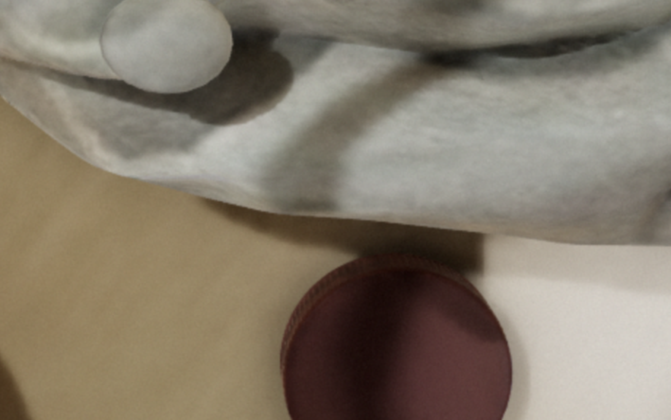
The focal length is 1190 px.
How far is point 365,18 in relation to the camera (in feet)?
0.522

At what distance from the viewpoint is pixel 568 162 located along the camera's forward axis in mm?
160

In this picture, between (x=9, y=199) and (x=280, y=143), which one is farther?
(x=9, y=199)

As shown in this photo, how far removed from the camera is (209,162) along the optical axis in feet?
0.530

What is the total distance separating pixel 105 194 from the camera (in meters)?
0.211

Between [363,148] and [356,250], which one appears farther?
[356,250]

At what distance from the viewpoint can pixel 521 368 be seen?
8.85 inches

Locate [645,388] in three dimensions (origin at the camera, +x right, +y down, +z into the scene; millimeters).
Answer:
(58, 33, 227)

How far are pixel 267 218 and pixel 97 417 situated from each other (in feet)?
0.163

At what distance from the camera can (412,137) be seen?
16.0cm

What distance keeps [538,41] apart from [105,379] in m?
0.104

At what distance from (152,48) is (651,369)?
0.126m

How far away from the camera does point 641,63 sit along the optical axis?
0.162 metres

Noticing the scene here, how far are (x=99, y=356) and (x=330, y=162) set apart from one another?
78mm

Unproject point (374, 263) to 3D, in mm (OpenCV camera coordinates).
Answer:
(7, 9, 212)

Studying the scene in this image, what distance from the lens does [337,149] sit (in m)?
0.160
